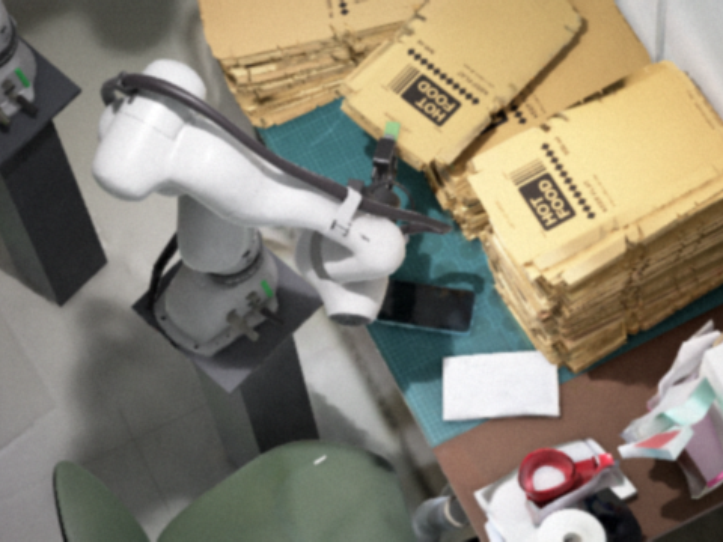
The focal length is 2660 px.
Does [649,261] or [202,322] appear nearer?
[649,261]

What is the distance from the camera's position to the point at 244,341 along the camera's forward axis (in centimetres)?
453.8

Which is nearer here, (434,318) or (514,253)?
(514,253)

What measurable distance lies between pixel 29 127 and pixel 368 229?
0.901 m

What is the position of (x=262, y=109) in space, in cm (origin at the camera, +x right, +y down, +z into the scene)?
(-17.3, -28.5, 468.3)

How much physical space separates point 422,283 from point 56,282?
3.463ft

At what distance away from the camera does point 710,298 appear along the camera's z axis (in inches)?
177.59

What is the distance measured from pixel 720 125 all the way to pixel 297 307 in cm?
81.7

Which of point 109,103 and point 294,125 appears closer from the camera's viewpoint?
point 109,103

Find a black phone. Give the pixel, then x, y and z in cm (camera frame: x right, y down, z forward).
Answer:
[437,300], at (13.0, 5.0, 453.7)

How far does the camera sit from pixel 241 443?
16.546 feet

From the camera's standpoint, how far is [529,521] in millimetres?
4357

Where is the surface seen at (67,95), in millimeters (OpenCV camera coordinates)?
(-525, -313, 4757)

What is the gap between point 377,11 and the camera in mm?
4605

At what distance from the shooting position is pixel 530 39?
442.5 cm

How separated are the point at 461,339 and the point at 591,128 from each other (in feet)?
1.623

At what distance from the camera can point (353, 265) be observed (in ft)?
13.530

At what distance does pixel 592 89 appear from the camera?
4426mm
